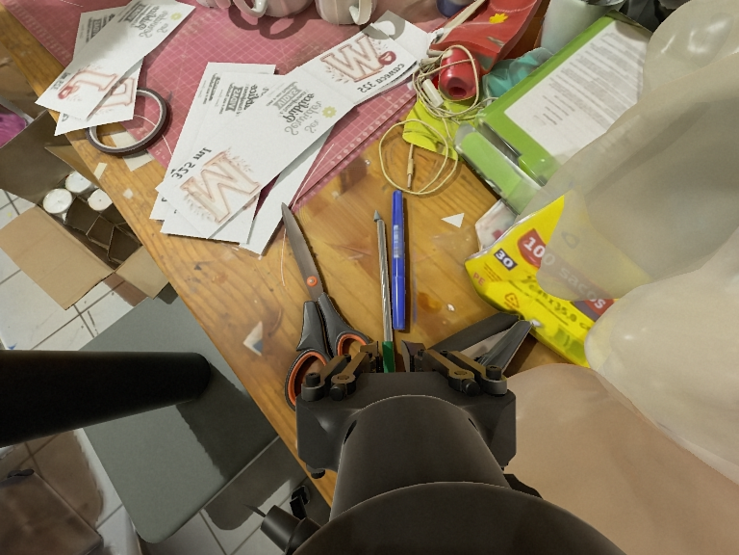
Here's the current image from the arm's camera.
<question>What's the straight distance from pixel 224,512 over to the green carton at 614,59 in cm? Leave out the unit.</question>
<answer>132.3</answer>
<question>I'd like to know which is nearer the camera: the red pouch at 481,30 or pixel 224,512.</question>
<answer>red pouch at 481,30</answer>
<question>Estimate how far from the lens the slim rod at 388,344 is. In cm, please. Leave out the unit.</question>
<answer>23.2</answer>
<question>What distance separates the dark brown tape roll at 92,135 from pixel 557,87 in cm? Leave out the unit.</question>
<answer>48.4</answer>
